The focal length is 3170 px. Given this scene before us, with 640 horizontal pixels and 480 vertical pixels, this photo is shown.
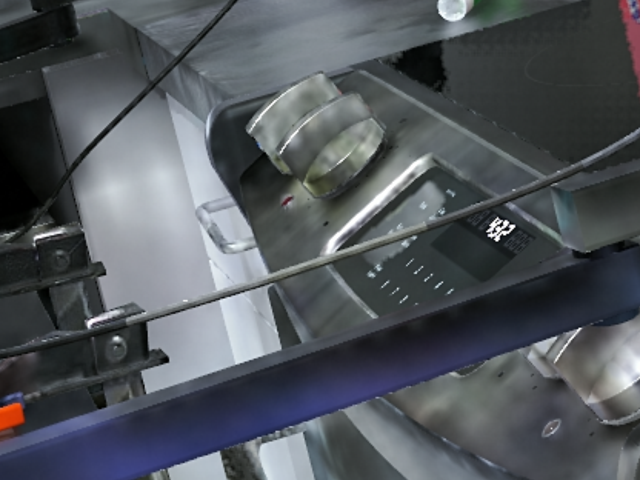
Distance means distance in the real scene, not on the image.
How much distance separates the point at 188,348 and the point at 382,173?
75.3 cm

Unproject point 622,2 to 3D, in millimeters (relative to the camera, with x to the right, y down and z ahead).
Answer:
(174, -137, 1831)

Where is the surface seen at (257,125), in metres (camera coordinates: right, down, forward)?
(-0.034, -0.062, 1.725)

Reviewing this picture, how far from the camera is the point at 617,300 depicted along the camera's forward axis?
3.406 ft

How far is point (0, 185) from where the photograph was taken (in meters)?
2.606

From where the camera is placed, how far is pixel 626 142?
97.3cm

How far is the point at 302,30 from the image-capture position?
6.675 ft

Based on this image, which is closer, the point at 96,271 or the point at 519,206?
the point at 519,206

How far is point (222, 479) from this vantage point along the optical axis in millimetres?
2381

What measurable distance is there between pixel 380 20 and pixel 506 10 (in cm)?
10.2

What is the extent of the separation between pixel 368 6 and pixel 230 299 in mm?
320

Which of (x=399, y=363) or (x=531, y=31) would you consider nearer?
(x=399, y=363)

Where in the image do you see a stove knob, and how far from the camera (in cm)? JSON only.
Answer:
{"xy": [336, 130], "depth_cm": 165.4}

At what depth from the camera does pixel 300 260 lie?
5.271ft

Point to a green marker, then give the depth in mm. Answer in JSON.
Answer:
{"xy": [466, 0], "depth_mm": 1930}

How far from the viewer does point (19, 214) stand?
8.115 feet

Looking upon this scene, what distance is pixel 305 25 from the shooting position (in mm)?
2048

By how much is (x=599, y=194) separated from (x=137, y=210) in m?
1.321

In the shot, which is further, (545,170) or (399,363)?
(545,170)
